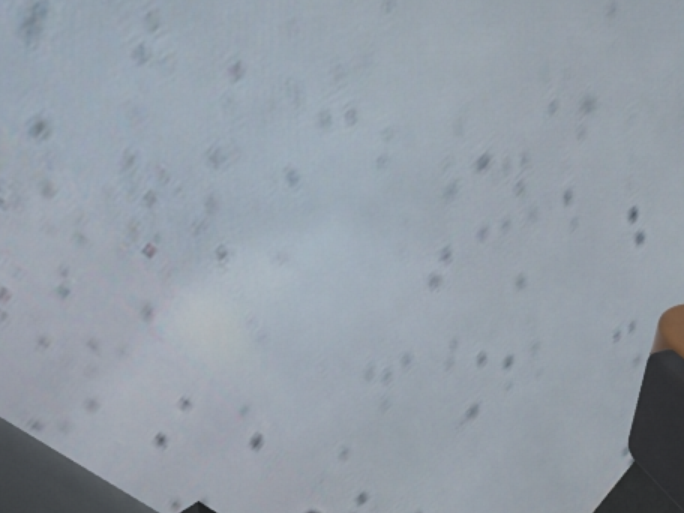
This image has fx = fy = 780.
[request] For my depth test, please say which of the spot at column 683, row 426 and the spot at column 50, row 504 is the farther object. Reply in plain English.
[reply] I think the spot at column 683, row 426.
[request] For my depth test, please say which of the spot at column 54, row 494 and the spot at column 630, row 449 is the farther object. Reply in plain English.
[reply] I think the spot at column 630, row 449.
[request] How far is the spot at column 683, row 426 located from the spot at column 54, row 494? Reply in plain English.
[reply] approx 5 inches
